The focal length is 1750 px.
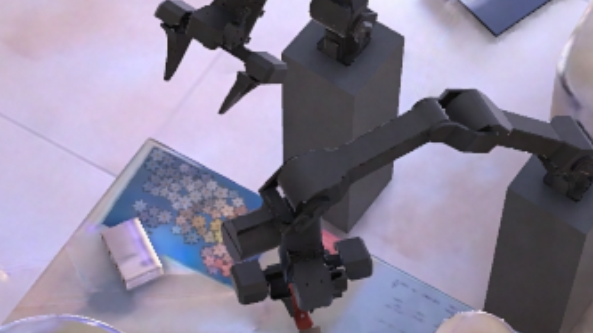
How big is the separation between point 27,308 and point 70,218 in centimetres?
62.8

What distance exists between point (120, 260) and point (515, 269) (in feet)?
2.20

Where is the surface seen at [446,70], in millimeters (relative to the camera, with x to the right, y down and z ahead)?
(280, -180, 3262)

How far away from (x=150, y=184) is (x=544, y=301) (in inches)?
26.81

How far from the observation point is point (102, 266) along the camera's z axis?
2515 mm

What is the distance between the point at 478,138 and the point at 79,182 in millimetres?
1065

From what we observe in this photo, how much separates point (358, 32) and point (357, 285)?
1.316 feet

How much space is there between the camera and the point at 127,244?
2505 millimetres

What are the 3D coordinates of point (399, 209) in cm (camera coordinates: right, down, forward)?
(18.3, 7.6, 310.7)

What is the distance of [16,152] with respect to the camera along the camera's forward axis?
3169 millimetres

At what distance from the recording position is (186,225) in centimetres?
254.9

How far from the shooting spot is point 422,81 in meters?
3.25

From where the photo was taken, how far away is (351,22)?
2.62 m

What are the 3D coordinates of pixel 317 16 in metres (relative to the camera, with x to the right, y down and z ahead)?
(0.032, -0.226, 2.644)

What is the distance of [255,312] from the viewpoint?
2.48m

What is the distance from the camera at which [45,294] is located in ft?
8.18

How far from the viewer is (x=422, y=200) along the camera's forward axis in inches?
122.68
